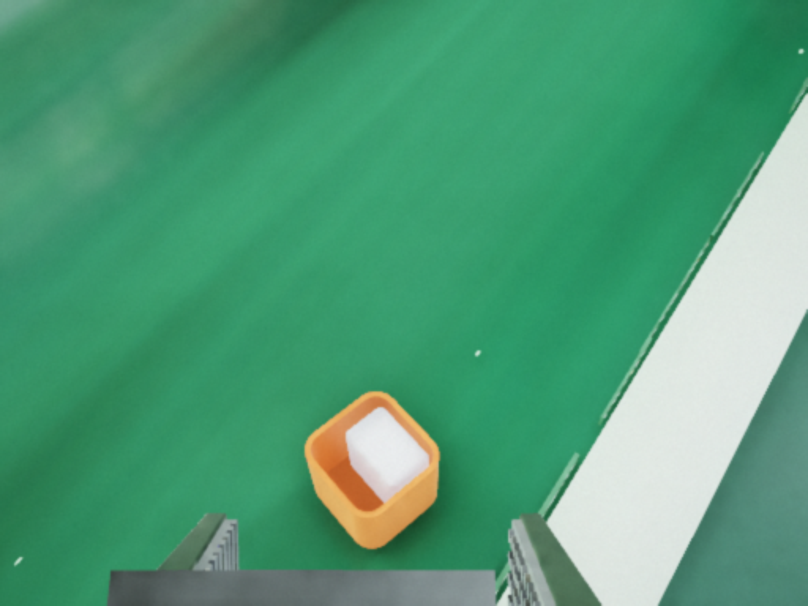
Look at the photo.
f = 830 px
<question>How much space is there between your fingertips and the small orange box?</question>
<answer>5.8 cm.</answer>
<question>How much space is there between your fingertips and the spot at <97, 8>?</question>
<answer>34.0 cm.</answer>
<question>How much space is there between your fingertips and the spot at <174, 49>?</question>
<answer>29.4 cm.</answer>
